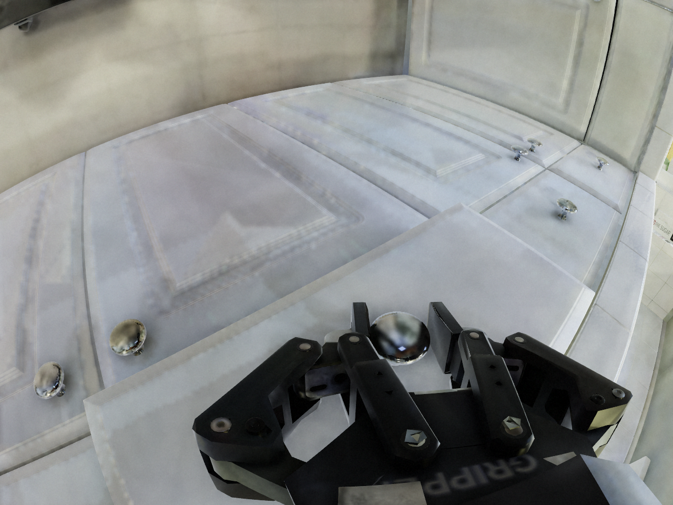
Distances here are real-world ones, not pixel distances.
point 126,422 / point 59,75 distance	75 cm
closer: point 624,184 or point 90,103	Point 624,184
point 421,121 depth	57 cm
point 585,129 distance from lens	59 cm
